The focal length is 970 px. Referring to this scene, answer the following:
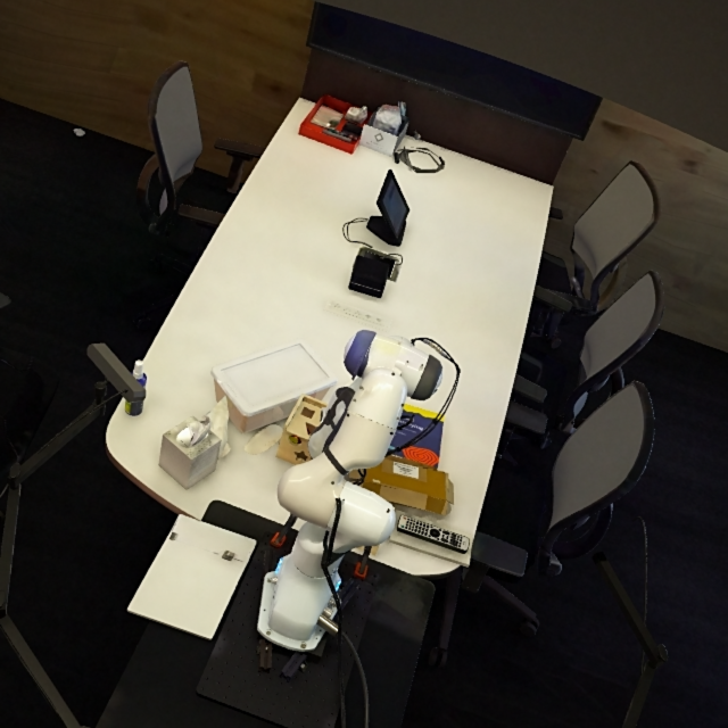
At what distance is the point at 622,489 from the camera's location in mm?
2722

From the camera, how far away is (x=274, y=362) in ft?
9.492

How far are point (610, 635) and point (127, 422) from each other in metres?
1.949

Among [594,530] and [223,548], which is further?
[594,530]

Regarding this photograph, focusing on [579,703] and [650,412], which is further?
[579,703]

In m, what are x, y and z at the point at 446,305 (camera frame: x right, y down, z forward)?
(0.295, -0.210, 3.487)

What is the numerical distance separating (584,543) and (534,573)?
0.522 meters

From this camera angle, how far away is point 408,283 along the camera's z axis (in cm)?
352.5

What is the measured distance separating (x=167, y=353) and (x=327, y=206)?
3.495 feet

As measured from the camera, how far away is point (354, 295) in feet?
11.159

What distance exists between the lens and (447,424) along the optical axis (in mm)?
3051

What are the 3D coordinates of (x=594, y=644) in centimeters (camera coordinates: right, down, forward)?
(83.1, 101.2, 351.2)

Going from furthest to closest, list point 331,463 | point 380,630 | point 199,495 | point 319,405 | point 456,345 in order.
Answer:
point 456,345, point 319,405, point 199,495, point 380,630, point 331,463

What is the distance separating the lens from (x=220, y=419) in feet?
8.999

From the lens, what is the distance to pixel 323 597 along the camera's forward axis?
84.81 inches

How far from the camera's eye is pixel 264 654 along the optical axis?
7.008 ft

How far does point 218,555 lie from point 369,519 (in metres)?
0.511
